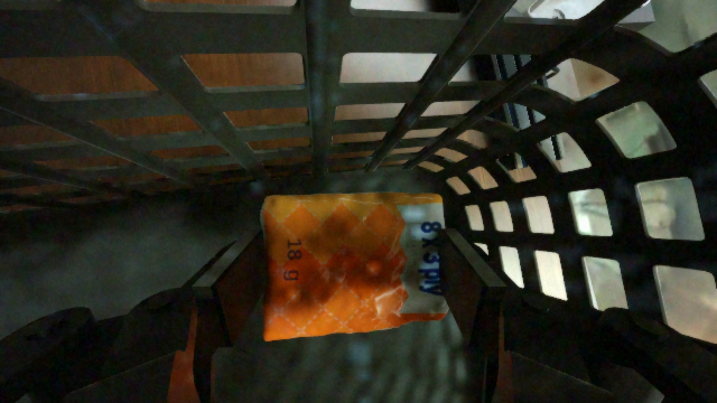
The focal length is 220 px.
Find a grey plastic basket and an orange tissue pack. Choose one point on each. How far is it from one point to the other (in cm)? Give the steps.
Grey plastic basket: pixel (128, 230), depth ≈ 14.9 cm
Orange tissue pack: pixel (329, 247), depth ≈ 8.3 cm
Difference in the image plane ≈ 14.2 cm
Depth difference = 14.9 − 8.3 = 6.6 cm
Distance = √(difference in the image plane² + depth difference²) = √(14.2² + 6.6²) = 15.7 cm
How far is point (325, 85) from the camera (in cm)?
6.4
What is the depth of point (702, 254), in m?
0.075
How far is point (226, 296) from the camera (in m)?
0.063
